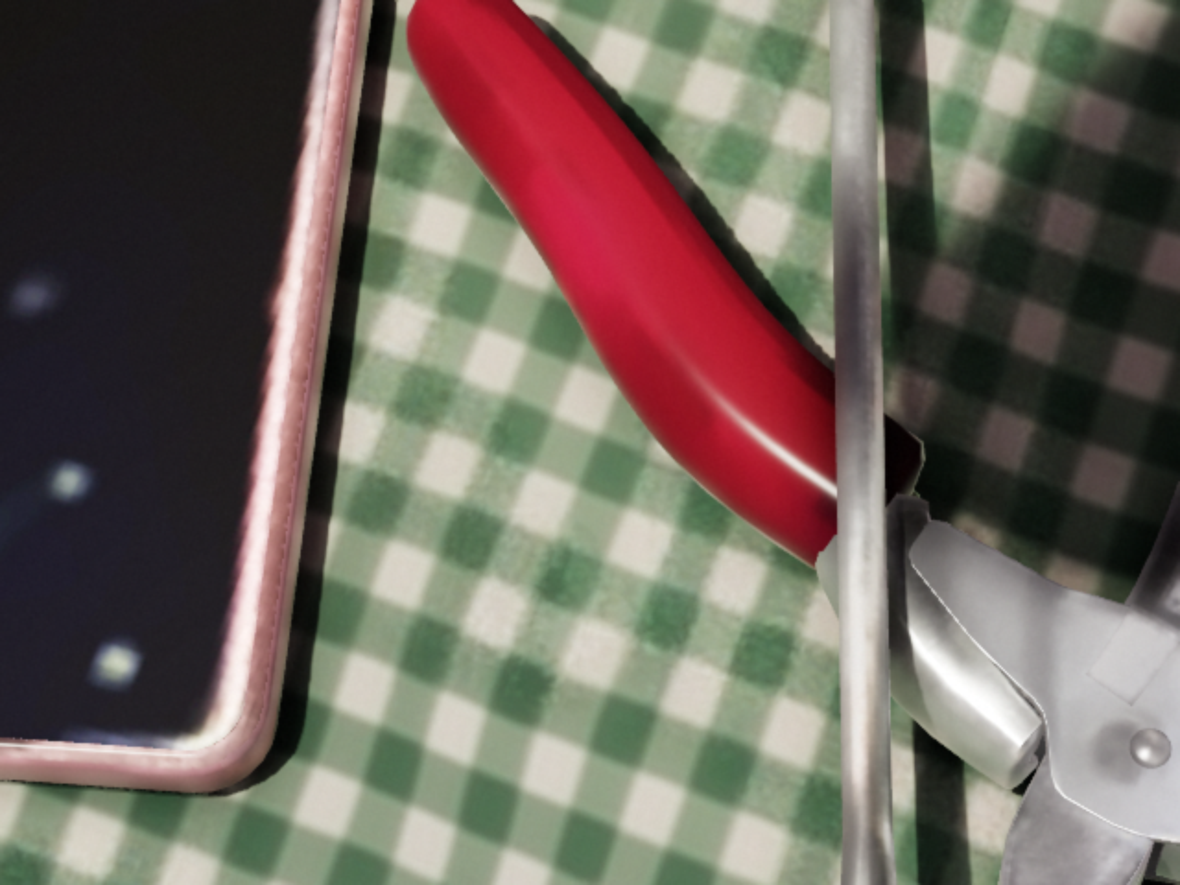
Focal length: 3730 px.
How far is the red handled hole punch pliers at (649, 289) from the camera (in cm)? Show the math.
Actual size ≈ 2.2 cm
Opposite edges: (589, 340), (711, 238)
Size in the image = √((711 − 589)² + (340 − 238)²) = 159 px
Depth = focal length × actual size ÷ size in the image = 3730 × 2.2 ÷ 159 = 51.6 cm
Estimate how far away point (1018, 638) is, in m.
0.475
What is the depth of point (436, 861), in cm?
49.0
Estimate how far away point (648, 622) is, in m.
0.501
